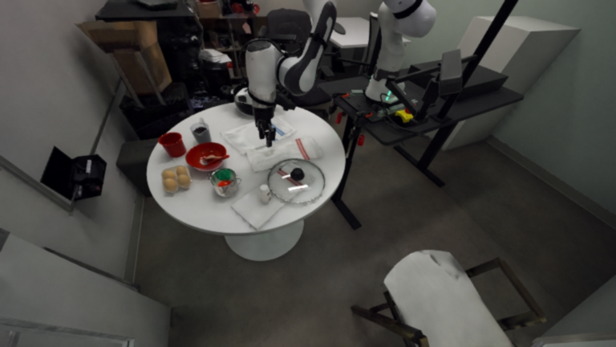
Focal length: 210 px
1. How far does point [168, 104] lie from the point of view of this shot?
145.9 cm, roughly.
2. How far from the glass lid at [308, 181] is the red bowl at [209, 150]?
Roughly 48.0 cm in a straight line.
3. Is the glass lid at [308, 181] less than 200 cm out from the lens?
yes
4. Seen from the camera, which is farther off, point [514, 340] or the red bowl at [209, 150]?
Looks like point [514, 340].
